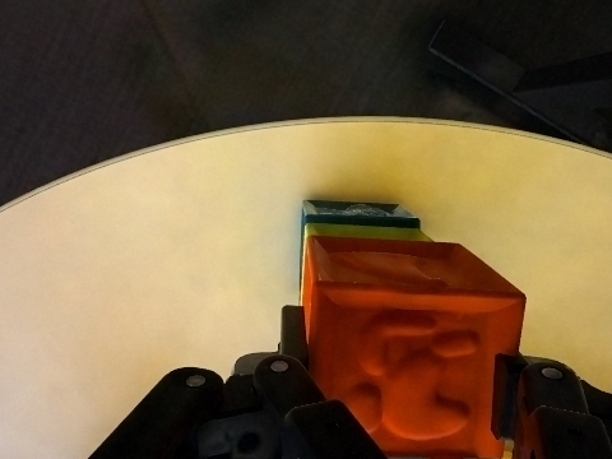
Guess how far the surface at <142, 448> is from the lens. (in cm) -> 9.5 cm.
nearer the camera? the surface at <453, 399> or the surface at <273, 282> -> The surface at <453, 399>.
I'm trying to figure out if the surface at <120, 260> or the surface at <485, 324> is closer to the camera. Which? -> The surface at <485, 324>.
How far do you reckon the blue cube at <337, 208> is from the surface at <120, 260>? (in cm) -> 12.8 cm.
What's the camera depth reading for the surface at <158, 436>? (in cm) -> 9.8 cm.
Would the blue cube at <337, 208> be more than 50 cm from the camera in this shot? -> No.
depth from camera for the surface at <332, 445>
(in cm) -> 9.0 cm.
